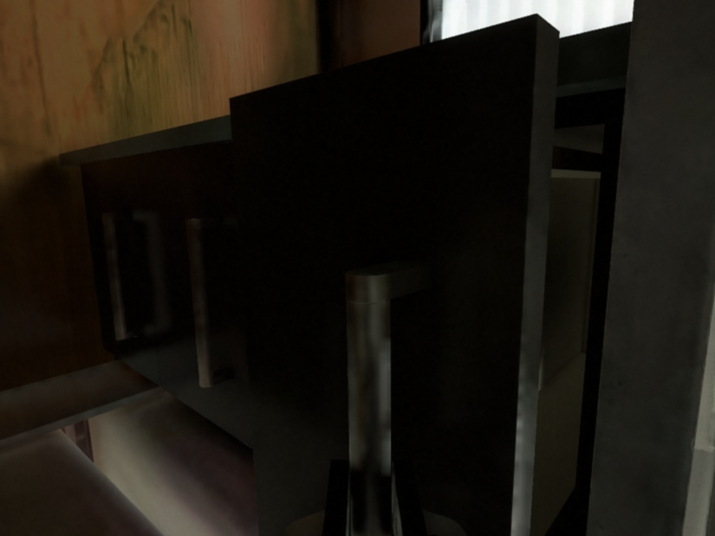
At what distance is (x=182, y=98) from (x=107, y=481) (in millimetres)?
742

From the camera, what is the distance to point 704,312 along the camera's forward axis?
0.563 ft

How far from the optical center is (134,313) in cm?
63.2

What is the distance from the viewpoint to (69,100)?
0.772m

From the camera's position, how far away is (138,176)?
55.4 centimetres

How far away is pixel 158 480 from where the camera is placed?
0.516m

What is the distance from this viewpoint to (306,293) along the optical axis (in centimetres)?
20.0

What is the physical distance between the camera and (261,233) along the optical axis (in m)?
0.216

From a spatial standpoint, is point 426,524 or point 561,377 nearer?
point 426,524

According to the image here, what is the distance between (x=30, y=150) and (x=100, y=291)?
0.890 ft

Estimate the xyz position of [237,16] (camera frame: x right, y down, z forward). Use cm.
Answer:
(-27.1, -57.0, 99.0)

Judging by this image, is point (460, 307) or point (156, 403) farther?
point (156, 403)

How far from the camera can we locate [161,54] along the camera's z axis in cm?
87.8

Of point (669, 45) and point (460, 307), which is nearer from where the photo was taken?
point (460, 307)

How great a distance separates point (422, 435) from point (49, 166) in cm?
85.2

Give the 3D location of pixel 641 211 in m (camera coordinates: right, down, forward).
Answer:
(0.118, -0.023, 0.181)

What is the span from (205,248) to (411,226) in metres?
0.358
